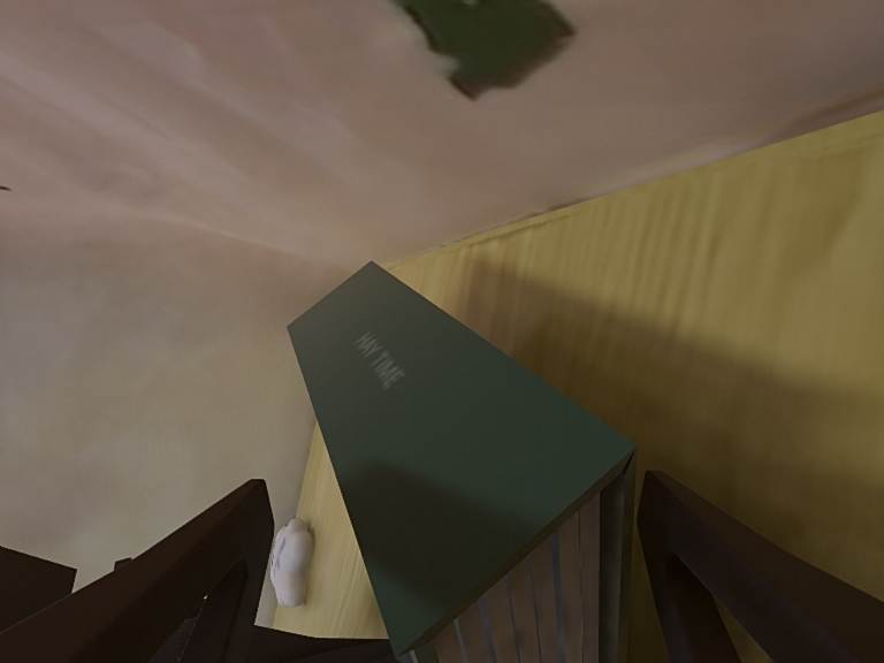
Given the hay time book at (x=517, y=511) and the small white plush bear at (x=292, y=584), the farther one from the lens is the small white plush bear.
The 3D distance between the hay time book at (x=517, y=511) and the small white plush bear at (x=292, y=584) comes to 35.3 centimetres.
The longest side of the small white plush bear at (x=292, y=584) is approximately 6.1 centimetres.
